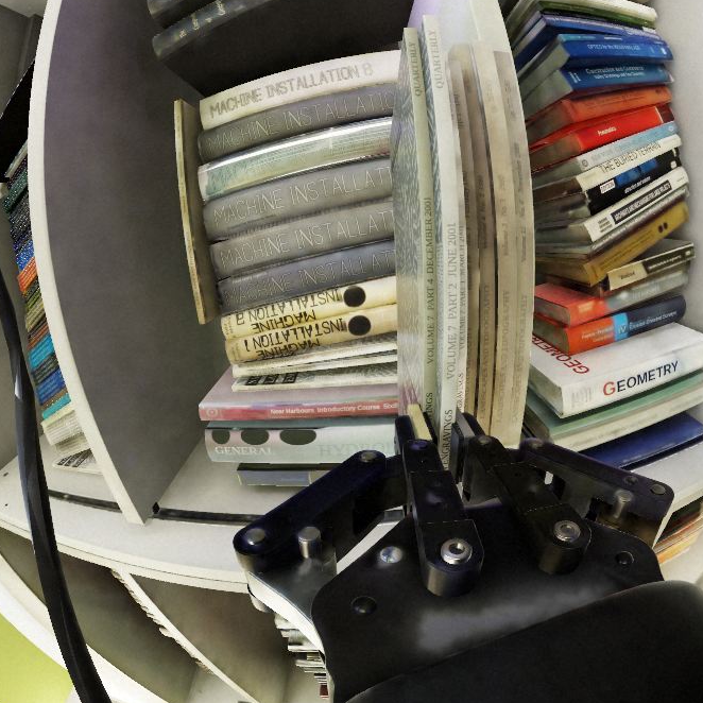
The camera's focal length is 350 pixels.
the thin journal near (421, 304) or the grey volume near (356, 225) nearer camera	thin journal
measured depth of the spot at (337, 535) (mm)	92
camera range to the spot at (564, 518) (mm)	62
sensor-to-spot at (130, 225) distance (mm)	332
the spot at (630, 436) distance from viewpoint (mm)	350
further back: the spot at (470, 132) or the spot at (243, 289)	spot at (243, 289)
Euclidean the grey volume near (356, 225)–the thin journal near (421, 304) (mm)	217
